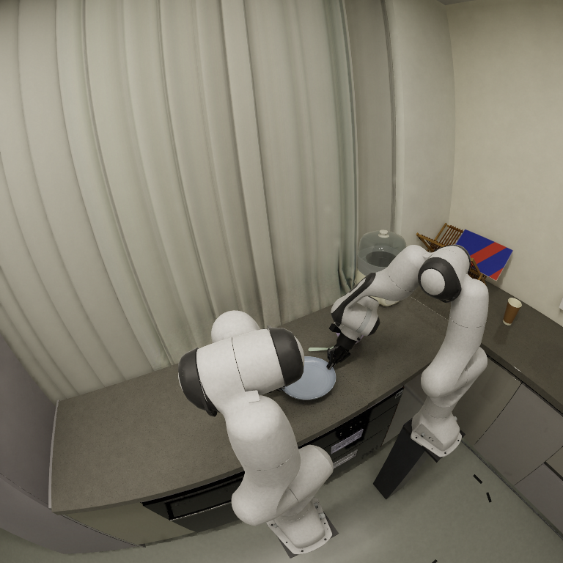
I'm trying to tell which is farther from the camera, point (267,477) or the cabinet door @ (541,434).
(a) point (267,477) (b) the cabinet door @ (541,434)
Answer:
(b) the cabinet door @ (541,434)
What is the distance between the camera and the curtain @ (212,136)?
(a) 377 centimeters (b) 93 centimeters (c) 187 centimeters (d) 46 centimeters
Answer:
(b) 93 centimeters
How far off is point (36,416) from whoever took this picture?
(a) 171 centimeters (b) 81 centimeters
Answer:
(b) 81 centimeters
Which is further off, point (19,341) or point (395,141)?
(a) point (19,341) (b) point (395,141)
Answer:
(b) point (395,141)
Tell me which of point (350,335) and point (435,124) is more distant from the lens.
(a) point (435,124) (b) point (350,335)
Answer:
(a) point (435,124)
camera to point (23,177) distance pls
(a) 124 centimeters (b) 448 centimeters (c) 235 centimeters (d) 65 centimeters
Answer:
(d) 65 centimeters
